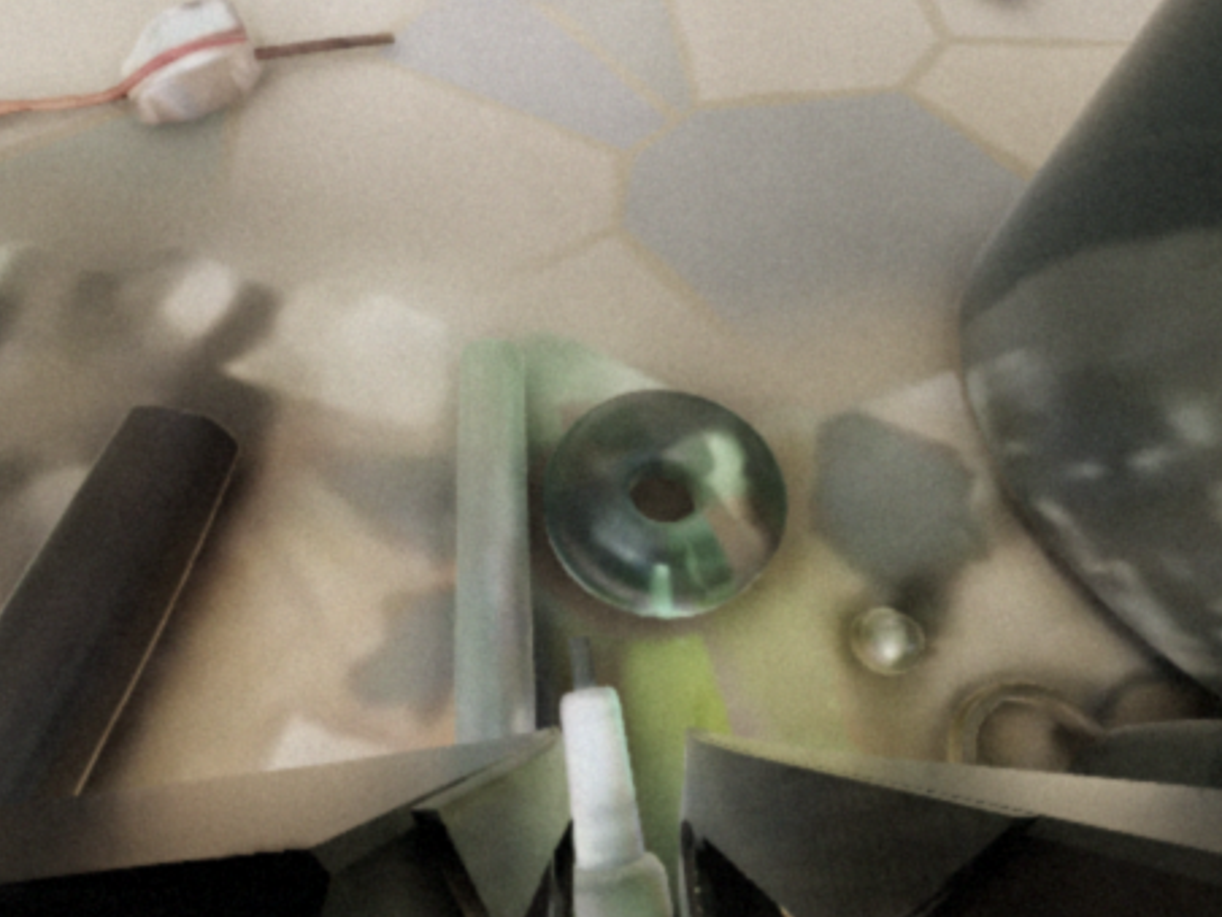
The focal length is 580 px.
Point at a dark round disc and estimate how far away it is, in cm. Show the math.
Pixel: (701, 428)
Endpoints: (544, 503), (788, 503)
Apparent span = 788 - 544 = 244 px
Actual span ~ 4.5 cm
Depth = focal length * actual span / apparent span = 580 * 4.5 / 244 = 10.7 cm
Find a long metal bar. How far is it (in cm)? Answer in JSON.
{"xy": [485, 666], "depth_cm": 9.2}
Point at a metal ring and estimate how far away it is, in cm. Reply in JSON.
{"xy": [966, 718], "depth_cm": 9.6}
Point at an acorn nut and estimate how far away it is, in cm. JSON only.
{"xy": [904, 647], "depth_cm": 9.7}
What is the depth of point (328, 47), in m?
0.172
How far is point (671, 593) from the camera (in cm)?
9.8
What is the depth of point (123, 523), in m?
0.097
